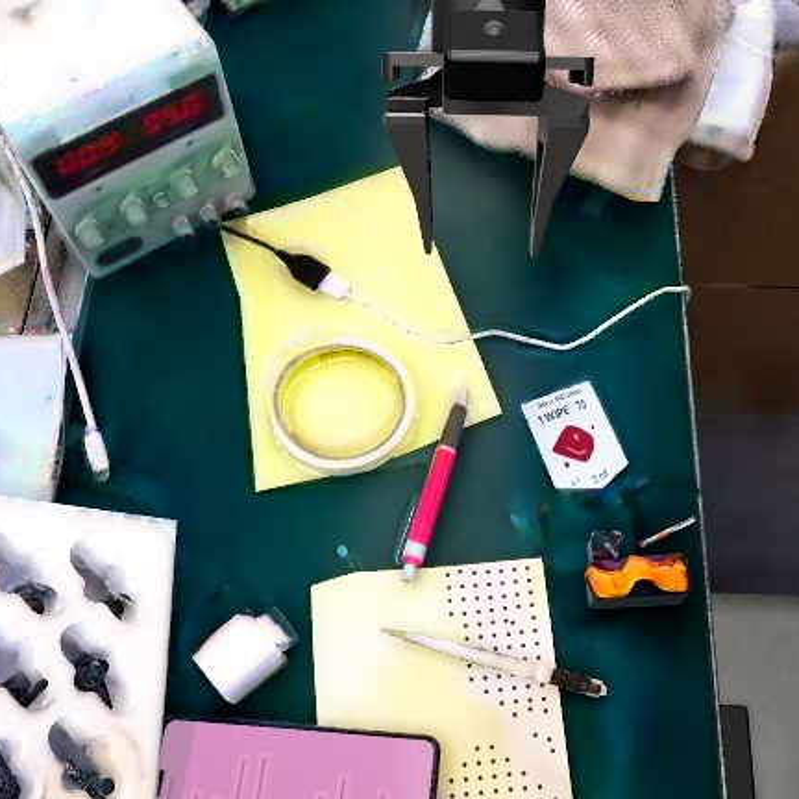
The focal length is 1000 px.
the small white block at column 239, row 657 measured width = 5.4 cm.
the white packet at column 594, row 459 measured width = 5.0 cm.
the white packet at column 594, row 459 long side = 7.2 cm.
estimated depth of the power supply at column 152, row 172 = 65.0 cm.
